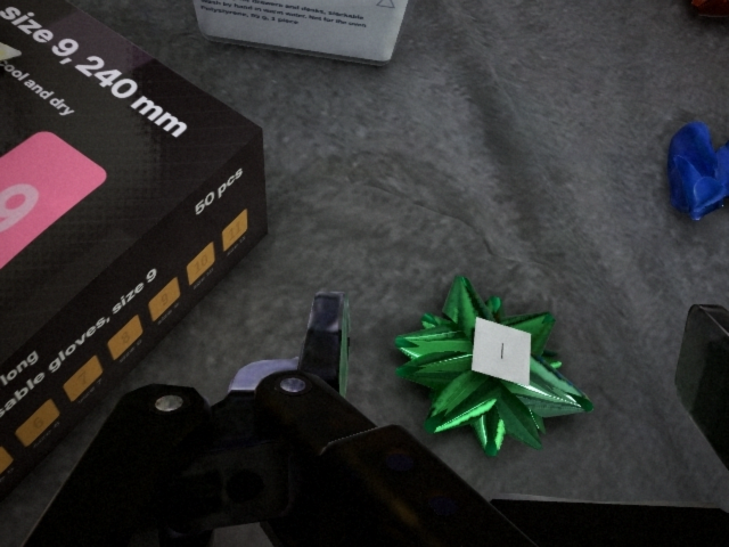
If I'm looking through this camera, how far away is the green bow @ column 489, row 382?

approx. 24.3 cm

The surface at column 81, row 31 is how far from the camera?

approx. 23.4 cm

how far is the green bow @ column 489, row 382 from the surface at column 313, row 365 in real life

approx. 12.5 cm

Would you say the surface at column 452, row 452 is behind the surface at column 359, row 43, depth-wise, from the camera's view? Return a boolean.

false

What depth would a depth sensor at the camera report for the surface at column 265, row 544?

approx. 21.9 cm

